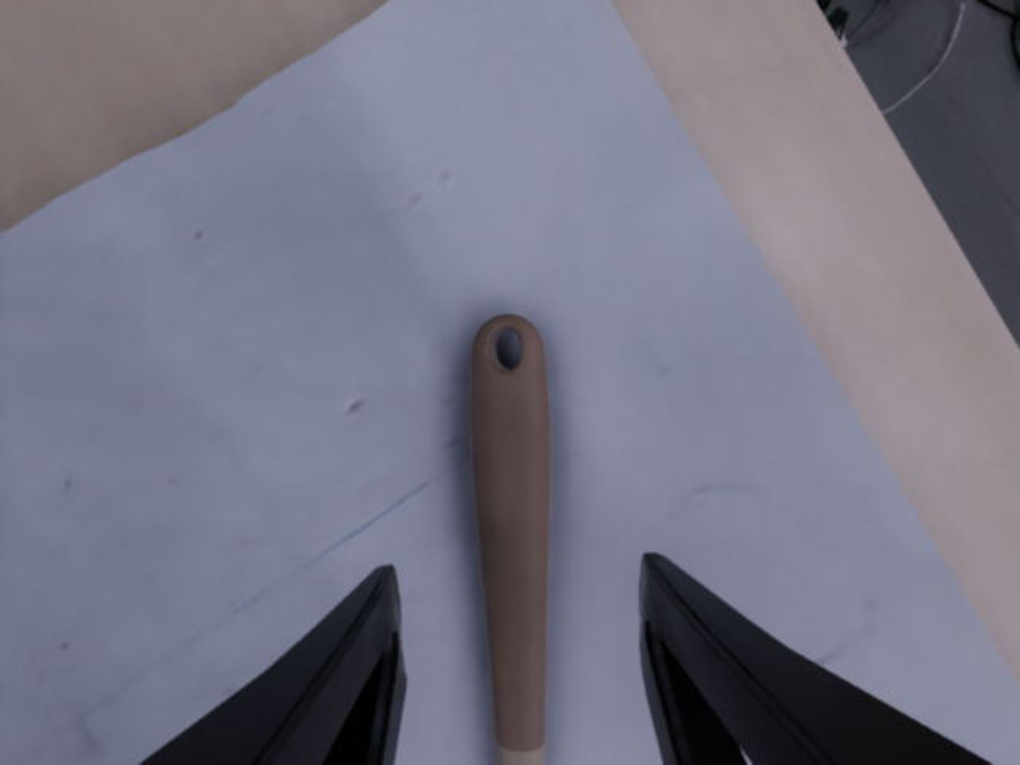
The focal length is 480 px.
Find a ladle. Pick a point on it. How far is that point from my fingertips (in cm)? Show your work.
Where the fingertips would meet: at (516, 588), depth ≈ 9.5 cm
Ladle: at (502, 509), depth ≈ 13.4 cm
Forward = object depth - fingertip depth = 13.4 - 9.5 = 3.9 cm
Right of the fingertips ≈ -0.3 cm
Down from the fingertips ≈ -0.6 cm
Straight-line distance = √(forward² + right² + down²) = √(3.9² + (-0.3)² + (-0.6)²) = 4.0 cm
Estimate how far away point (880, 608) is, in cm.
15.7
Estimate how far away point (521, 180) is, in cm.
14.9
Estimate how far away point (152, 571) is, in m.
0.147
